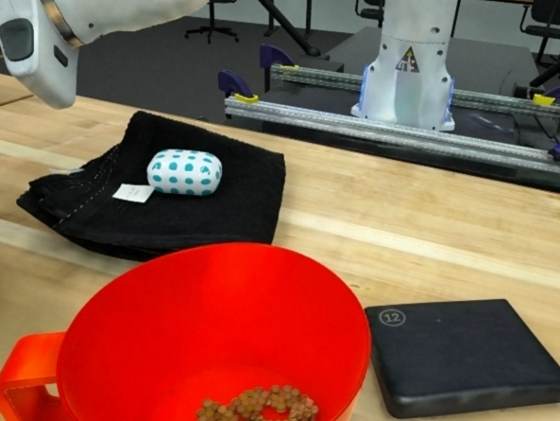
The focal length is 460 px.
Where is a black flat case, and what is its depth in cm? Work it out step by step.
Location: (495, 353)
Edge pixels: (372, 364), (545, 348)
Size in the image = sqrt((545 - 372)**2 + (364 - 348)**2) = 174 px
Actual size ~ 12.1 cm
Depth = focal length * actual size / size in the image = 460 * 12.1 / 174 = 32.0 cm
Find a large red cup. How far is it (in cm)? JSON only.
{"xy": [211, 304], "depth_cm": 28.5}
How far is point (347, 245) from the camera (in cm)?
43.0
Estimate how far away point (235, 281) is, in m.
0.284
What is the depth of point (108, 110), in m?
0.671
